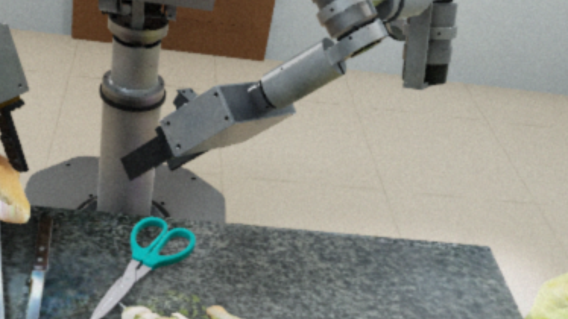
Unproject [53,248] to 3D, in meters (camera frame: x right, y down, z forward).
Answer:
(-0.318, 0.123, 1.018)

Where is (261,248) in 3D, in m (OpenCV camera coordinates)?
(-0.033, 0.131, 1.102)

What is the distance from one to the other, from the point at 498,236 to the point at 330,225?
613mm

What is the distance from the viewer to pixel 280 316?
0.994 metres

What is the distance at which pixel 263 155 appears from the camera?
279.5cm

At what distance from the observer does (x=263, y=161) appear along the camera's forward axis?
2762 millimetres

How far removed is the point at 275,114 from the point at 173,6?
72.9cm

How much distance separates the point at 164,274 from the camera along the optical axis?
101.8 centimetres

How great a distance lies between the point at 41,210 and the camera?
1079 mm

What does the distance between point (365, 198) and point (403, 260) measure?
5.096 feet

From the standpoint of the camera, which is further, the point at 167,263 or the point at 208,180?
the point at 208,180

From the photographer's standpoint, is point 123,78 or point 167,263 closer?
point 167,263

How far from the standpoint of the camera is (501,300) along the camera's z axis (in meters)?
1.109

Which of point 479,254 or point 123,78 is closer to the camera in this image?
point 479,254

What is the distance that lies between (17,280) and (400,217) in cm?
183.7

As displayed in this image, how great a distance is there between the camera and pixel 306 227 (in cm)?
248.8

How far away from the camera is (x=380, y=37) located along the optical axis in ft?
2.398
